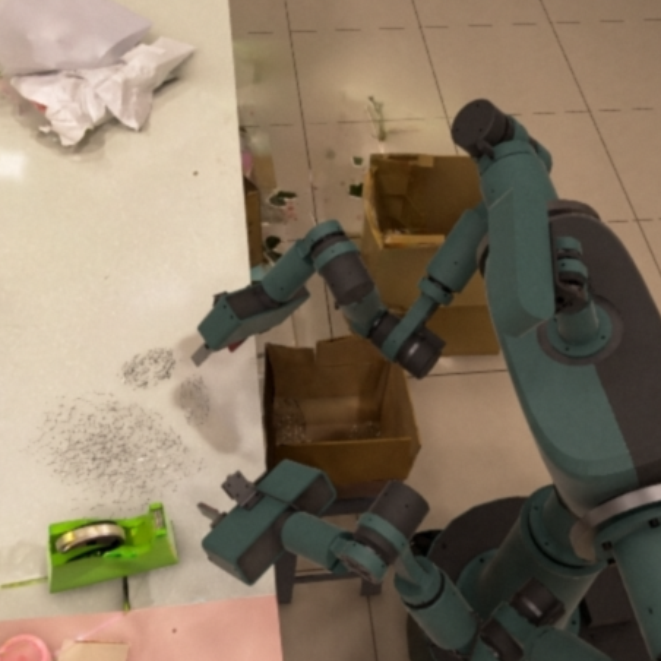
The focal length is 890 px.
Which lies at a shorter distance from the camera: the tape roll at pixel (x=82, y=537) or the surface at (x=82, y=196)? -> the tape roll at pixel (x=82, y=537)
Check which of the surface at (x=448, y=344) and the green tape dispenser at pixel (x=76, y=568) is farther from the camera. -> the surface at (x=448, y=344)
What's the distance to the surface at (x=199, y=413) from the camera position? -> 1.34 meters
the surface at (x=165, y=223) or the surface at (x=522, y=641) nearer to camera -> the surface at (x=522, y=641)
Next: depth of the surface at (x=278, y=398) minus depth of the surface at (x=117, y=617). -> 0.60 meters
